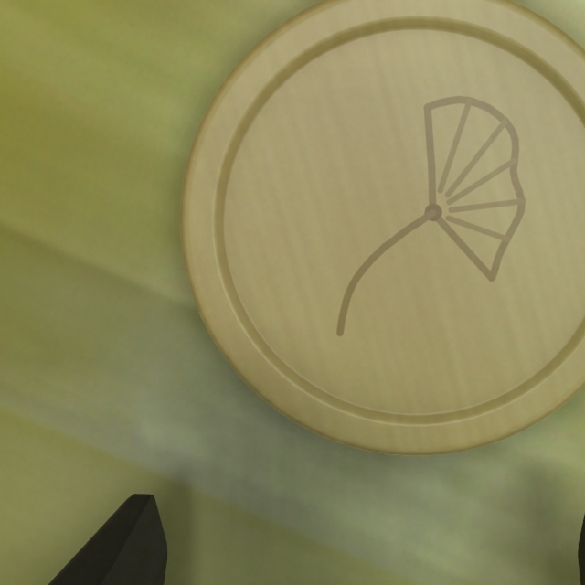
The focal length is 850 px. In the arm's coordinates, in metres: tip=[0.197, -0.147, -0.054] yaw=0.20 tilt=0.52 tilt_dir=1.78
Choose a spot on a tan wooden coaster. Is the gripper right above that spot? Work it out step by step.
Tan wooden coaster: at (378, 260)
Going straight down, the gripper lands at: (377, 460)
Error right in the image ≈ 0.000 m
Error up in the image ≈ 0.037 m
Image right, in the arm's axes = (cos(yaw), sin(yaw)) = (cos(0.20), sin(0.20)) = (0.980, 0.199)
Image up, in the arm's axes = (-sin(yaw), cos(yaw)) = (-0.199, 0.980)
Move = error right * image right + error up * image up = 0.000 * (0.980, 0.199) + 0.037 * (-0.199, 0.980) = (-0.007, 0.036) m
Target = tip + move = (0.197, -0.147) + (-0.007, 0.036) = (0.190, -0.111) m
Length of the move = sqrt((-0.007)^2 + 0.036^2) = 0.037 m
Lined up (within 0.02 m)? 0.037 >= 0.02, so no
